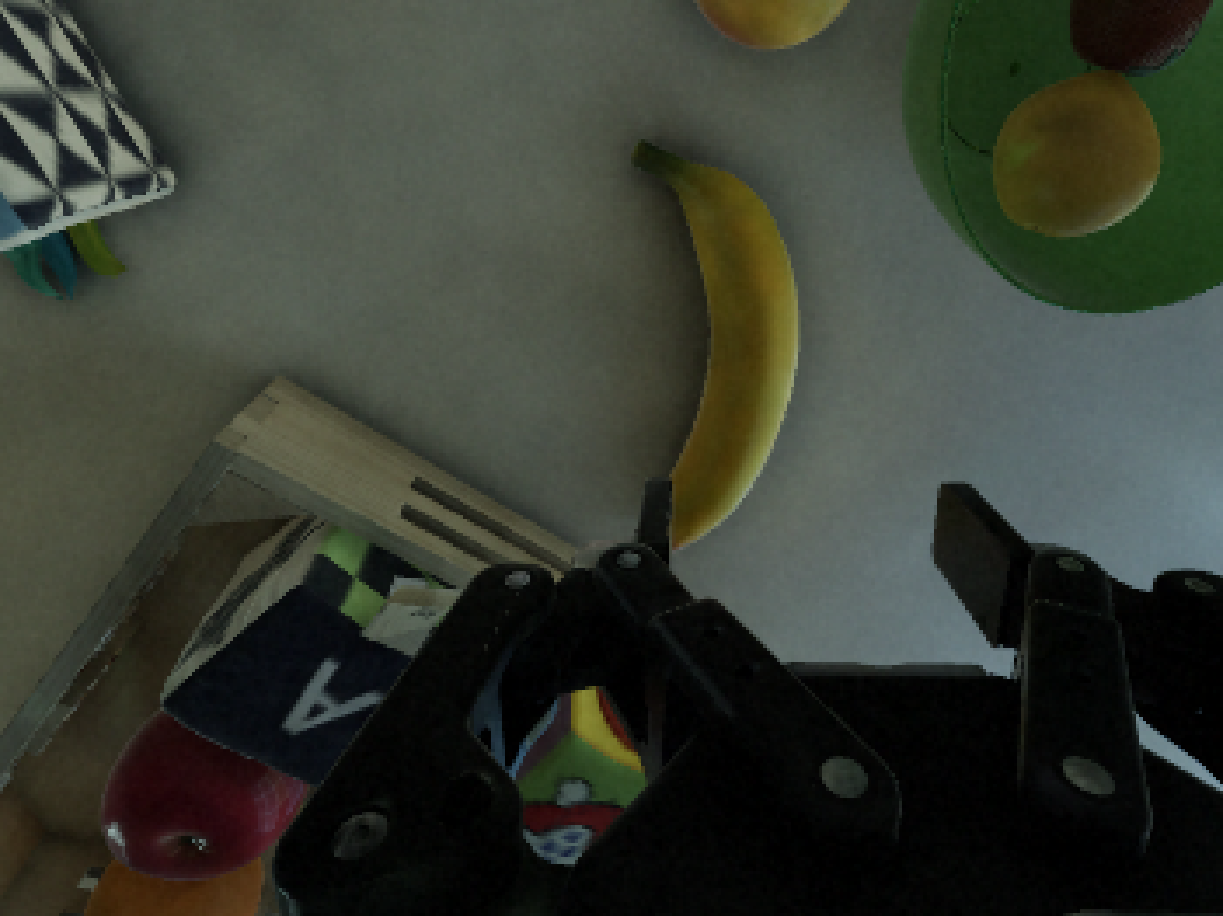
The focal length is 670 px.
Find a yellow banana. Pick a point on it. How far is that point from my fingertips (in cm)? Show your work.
Where the fingertips would meet: at (802, 508), depth ≈ 17.2 cm
Yellow banana: at (736, 384), depth ≈ 26.3 cm
Ahead = object depth - fingertip depth = 26.3 - 17.2 = 9.1 cm
Right of the fingertips ≈ -1.0 cm
Down from the fingertips ≈ -3.2 cm
Total distance = √(ahead² + right² + down²) = √(9.1² + (-1.0)² + (-3.2)²) = 9.7 cm
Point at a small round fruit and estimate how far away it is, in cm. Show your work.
Location: (1060, 141)
Edge pixels: (1049, 83), (1098, 229)
Size in pixels = √((1098 - 1049)² + (229 - 83)²) = 154 px
Actual size ≈ 5.8 cm
Distance from the camera = focal length × actual size / size in pixels = 670 × 5.8 / 154 = 25.2 cm
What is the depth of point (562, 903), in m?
0.066
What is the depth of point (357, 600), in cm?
23.1
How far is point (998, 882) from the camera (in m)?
0.066
